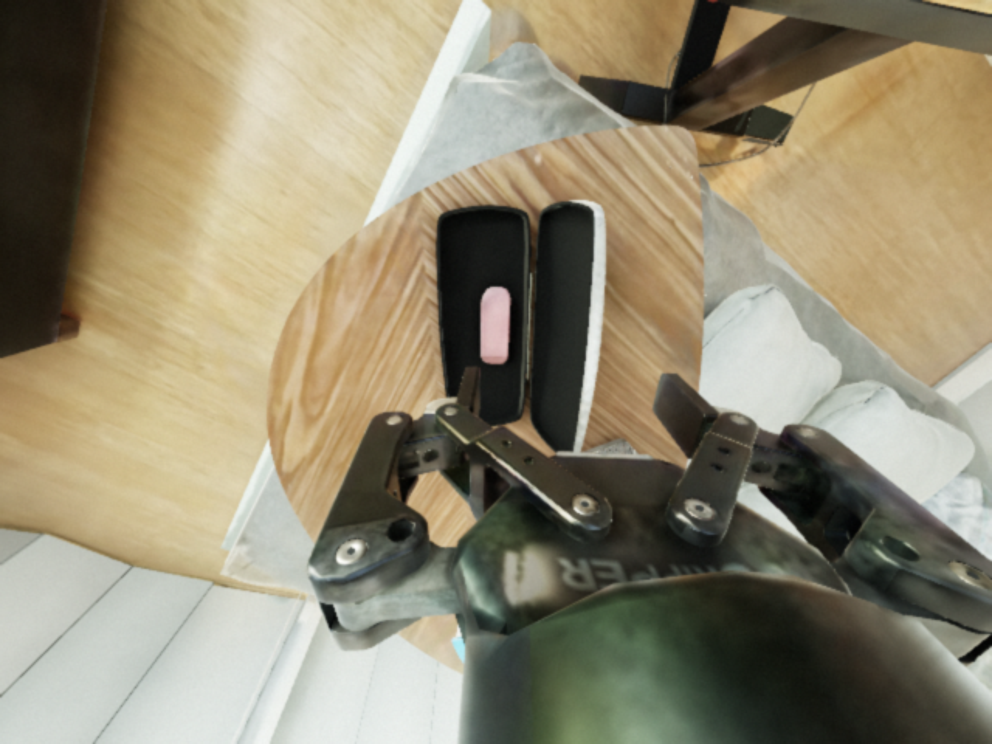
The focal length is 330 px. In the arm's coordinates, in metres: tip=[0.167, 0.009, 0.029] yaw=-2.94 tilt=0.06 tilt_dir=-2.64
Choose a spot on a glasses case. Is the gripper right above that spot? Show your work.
Glasses case: pixel (568, 354)
Where the gripper would land: (542, 332)
Gap right in the image ≈ 0.015 m
Gap up in the image ≈ -0.009 m
Image right, in the arm's axes = (cos(yaw), sin(yaw)) = (cos(-2.94), sin(-2.94)) = (-0.980, -0.200)
Image up, in the arm's axes = (-sin(yaw), cos(yaw)) = (0.200, -0.980)
Move = gap right · image right + gap up · image up = 0.015 · (-0.980, -0.200) + (-0.009) · (0.200, -0.980) = (-0.017, 0.006) m
Target = tip + move = (0.167, 0.009) + (-0.017, 0.006) = (0.150, 0.015) m
Distance to move = √((-0.017)² + 0.006²) = 0.018 m
Lined up (within 0.02 m)? 0.018 < 0.02, so yes
